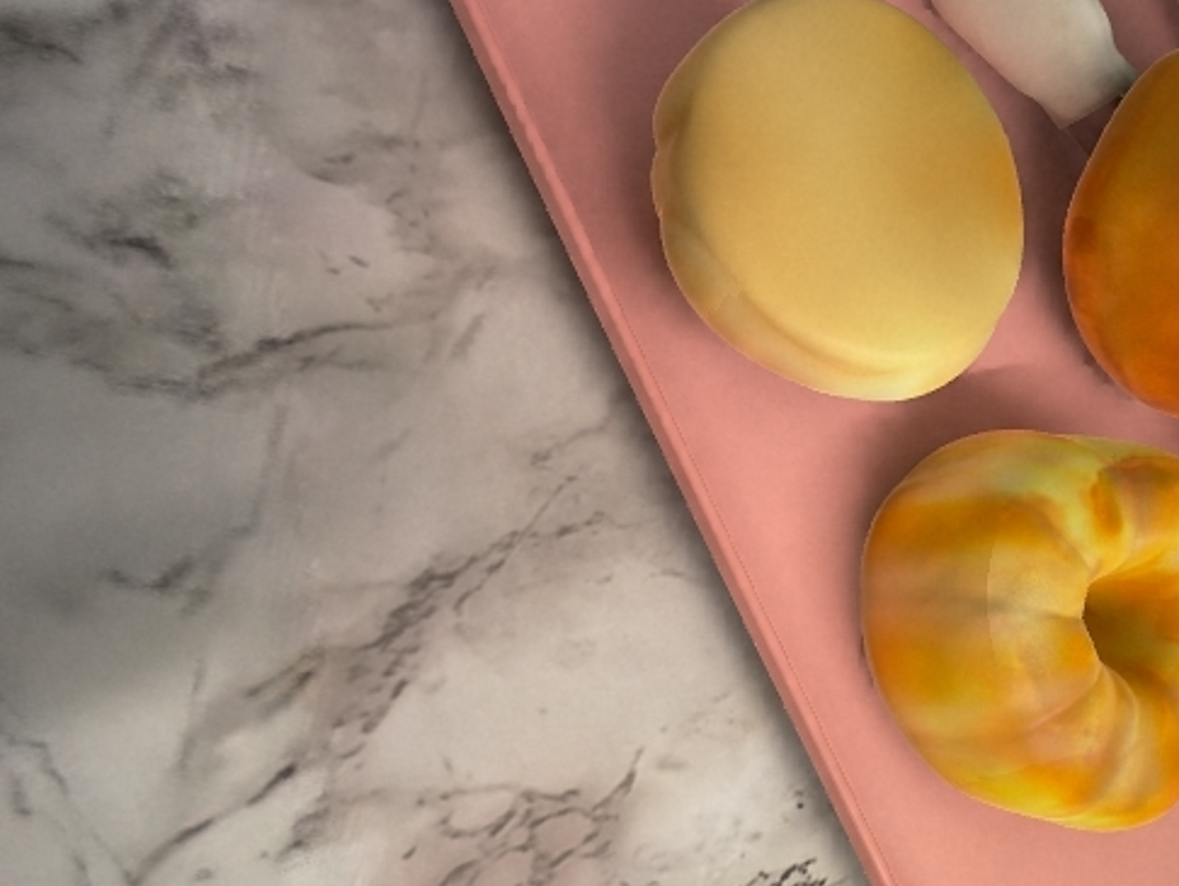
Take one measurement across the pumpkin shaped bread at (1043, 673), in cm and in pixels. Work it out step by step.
Physical size ~ 8.5 cm
Edges: (1006, 810), (1107, 439)
Size in pixels = sqrt((1107 - 1006)**2 + (810 - 439)**2) = 385 px
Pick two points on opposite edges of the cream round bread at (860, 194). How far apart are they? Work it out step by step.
Physical size ~ 7.3 cm
Edges: (652, 194), (1020, 194)
Size in pixels = 1020 - 652 = 368 px
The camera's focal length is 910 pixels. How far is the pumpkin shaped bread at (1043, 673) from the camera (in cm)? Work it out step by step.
Distance from the camera = focal length * physical size / size in pixels = 910 * 8.5 / 385 = 20.1 cm
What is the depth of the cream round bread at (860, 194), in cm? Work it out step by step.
Distance from the camera = focal length * physical size / size in pixels = 910 * 7.3 / 368 = 18.1 cm
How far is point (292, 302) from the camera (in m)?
0.174
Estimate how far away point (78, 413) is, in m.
0.159
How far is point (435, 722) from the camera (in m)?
0.176
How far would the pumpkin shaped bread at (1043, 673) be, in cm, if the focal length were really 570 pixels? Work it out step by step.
Distance from the camera = focal length * physical size / size in pixels = 570 * 8.5 / 385 = 12.6 cm
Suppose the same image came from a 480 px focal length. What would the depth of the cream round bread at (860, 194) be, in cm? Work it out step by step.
Distance from the camera = focal length * physical size / size in pixels = 480 * 7.3 / 368 = 9.5 cm
